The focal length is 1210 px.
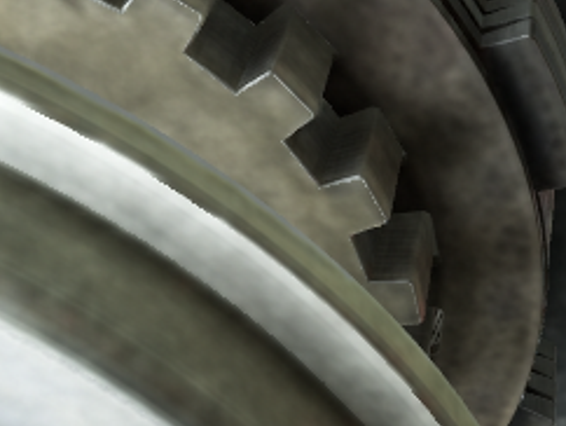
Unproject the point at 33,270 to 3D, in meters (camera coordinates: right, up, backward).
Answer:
(-0.013, -0.003, -0.061)

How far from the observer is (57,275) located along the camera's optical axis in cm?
6.2

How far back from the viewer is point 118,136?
0.202 feet

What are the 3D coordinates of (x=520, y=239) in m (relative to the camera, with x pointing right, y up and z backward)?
(0.021, -0.002, -0.109)

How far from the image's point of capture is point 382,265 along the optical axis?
0.347 ft

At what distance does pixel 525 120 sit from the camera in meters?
0.103

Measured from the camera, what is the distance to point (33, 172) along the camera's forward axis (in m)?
0.063

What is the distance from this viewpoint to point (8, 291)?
6.0 cm

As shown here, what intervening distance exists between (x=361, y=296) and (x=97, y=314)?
0.015m

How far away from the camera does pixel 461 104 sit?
0.101m

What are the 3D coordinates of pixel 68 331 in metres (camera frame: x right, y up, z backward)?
(-0.011, -0.006, -0.061)

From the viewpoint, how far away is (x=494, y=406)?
0.123 metres

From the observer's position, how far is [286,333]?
0.219 feet

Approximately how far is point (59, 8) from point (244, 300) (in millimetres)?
37
